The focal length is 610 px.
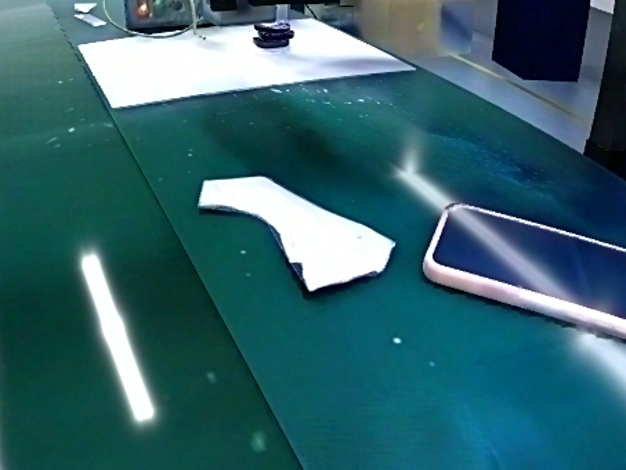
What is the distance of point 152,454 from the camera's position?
221mm

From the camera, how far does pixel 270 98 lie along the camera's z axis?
55.4 cm

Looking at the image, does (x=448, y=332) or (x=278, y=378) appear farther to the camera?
(x=448, y=332)

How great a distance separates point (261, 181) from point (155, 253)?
9.7 cm

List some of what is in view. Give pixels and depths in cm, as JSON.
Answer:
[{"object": "white rectangular sheet", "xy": [219, 69], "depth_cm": 61.8}, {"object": "phone", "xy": [568, 274], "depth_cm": 32.3}, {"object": "white tissue", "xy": [308, 228], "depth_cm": 35.5}]

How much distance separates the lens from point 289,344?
0.912 ft

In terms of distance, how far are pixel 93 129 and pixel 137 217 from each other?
162 millimetres

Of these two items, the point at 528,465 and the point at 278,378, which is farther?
the point at 278,378

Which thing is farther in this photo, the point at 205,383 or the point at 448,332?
the point at 448,332

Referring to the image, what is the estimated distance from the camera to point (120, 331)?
0.280m

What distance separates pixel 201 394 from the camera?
251 millimetres

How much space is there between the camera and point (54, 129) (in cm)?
48.8

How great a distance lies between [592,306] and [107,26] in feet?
2.468

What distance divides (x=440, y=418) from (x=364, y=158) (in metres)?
0.246

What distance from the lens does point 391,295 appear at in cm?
31.5

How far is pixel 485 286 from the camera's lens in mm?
312

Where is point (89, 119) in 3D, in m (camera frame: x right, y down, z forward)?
(-0.196, -0.105, 0.508)

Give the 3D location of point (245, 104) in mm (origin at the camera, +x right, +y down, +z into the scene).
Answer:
(-59, -118, 539)
